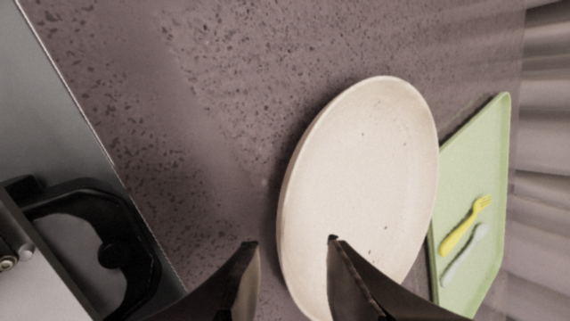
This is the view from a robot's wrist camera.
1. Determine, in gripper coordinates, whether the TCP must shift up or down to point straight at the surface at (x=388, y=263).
down
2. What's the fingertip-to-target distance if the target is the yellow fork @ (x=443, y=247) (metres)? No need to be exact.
0.33
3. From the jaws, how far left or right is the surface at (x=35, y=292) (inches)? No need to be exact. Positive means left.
+7
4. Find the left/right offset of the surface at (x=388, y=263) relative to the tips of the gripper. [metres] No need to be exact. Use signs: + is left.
-0.10
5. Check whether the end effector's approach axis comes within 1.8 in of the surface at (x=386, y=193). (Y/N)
N
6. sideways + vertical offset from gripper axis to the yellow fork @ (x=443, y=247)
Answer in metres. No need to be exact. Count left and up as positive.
[-0.21, -0.12]
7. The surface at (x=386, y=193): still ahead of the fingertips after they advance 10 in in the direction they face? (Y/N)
N
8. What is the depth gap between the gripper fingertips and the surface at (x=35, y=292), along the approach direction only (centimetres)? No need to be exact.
6
